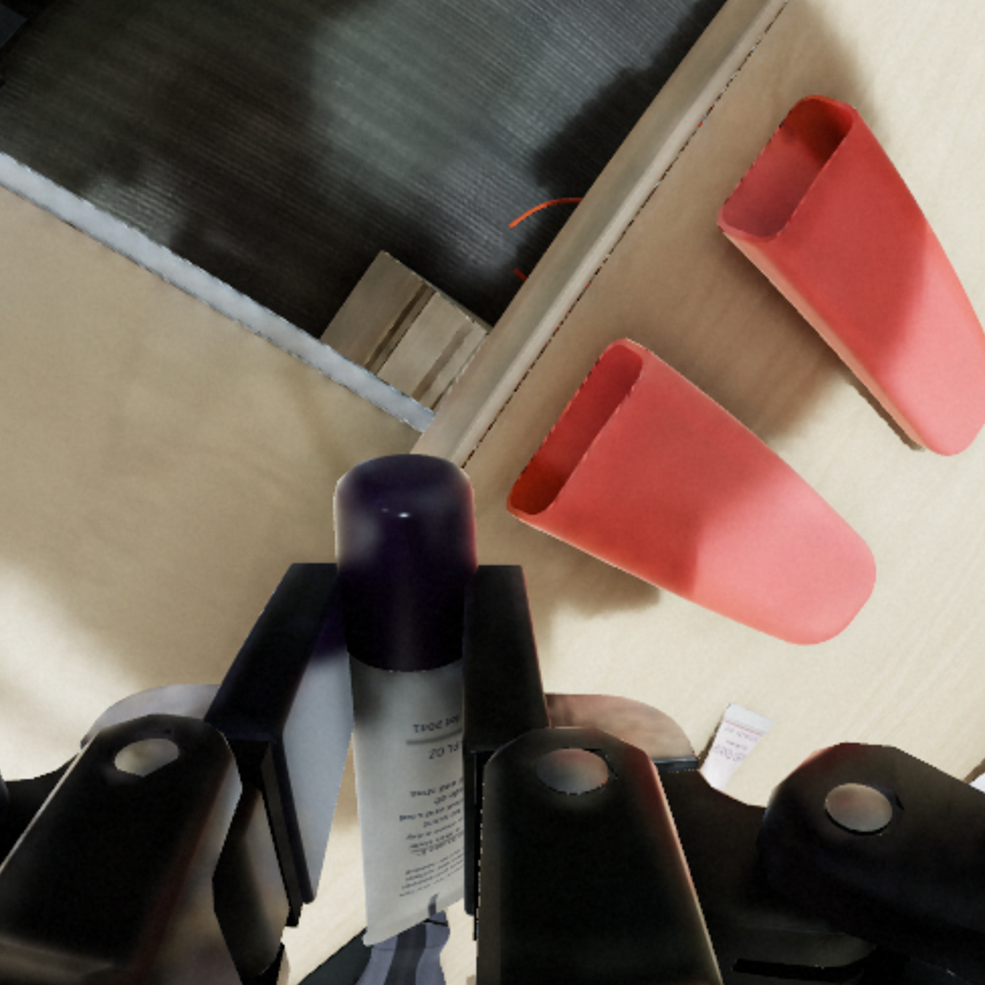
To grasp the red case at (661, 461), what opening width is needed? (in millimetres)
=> Around 41 mm across.
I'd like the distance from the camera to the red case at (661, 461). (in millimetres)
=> Looks like 139 mm.
